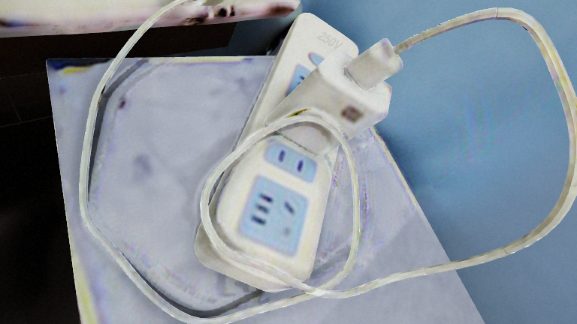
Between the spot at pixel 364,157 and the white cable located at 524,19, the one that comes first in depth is the white cable located at 524,19.
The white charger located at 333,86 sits 123 millimeters from the camera.
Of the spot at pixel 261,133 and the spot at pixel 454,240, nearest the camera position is the spot at pixel 261,133.
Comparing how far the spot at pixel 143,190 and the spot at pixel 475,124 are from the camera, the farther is the spot at pixel 475,124.
